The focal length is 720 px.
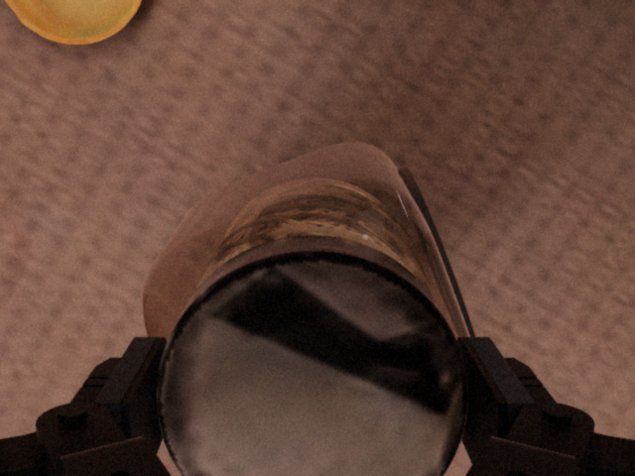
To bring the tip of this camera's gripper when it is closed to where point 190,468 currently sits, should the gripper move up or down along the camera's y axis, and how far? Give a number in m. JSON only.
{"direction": "down", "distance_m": 0.018}

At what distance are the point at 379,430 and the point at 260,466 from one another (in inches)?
1.07

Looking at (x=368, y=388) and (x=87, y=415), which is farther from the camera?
(x=368, y=388)

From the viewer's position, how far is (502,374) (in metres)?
0.14

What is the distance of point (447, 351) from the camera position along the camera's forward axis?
0.15 meters

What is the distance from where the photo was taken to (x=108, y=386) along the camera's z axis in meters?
0.14

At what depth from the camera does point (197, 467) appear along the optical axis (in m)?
0.16

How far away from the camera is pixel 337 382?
0.500 feet

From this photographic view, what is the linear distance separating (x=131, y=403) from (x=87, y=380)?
0.071ft

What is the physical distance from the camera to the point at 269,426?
0.507 feet

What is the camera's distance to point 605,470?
0.383ft

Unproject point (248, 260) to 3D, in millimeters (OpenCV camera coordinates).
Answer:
(-15, 5, 152)

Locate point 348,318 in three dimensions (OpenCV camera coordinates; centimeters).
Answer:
(0.6, 1.7, 14.9)

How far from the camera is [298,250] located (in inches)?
5.87

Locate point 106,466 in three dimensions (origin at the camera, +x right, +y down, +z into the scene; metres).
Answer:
(-0.029, 0.031, 0.097)

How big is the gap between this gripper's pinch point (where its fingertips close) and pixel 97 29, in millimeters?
148

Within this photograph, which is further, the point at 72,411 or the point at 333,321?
the point at 333,321

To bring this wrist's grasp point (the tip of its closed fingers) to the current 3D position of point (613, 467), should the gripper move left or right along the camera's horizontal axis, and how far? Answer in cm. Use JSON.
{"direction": "right", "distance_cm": 4.9}

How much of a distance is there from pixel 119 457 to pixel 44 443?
21mm

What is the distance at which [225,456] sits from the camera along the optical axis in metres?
0.16

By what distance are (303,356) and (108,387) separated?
0.04 metres

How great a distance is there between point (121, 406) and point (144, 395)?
0.01 meters

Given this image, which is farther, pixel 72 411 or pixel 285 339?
pixel 285 339

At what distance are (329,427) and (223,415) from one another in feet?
0.08

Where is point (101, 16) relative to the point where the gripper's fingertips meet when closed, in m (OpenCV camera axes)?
(-0.073, -0.109, 0.077)
